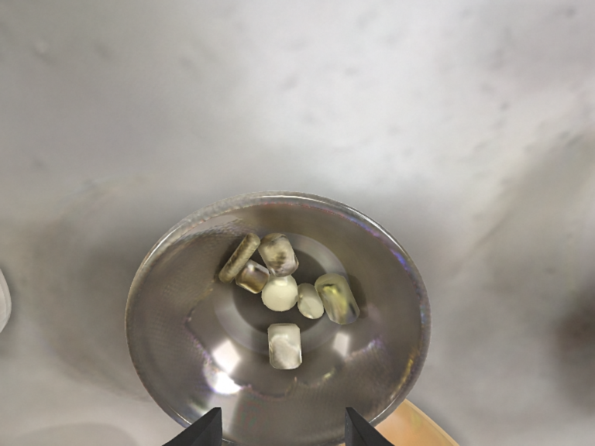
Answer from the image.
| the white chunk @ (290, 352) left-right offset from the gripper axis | 0.1 centimeters right. |
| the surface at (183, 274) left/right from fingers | 5.5 centimeters left. |
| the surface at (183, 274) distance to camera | 17.8 centimeters. |
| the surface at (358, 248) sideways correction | 3.7 centimeters right. |
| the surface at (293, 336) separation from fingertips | 7.2 centimeters. |
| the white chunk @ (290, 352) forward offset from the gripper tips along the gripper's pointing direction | 6.9 centimeters. |
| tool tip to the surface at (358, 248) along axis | 5.6 centimeters. |
